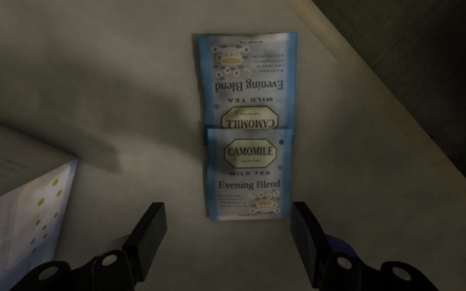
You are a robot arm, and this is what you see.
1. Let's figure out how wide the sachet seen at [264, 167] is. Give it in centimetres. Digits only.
6.7
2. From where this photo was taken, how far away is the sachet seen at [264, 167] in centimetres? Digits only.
15.5
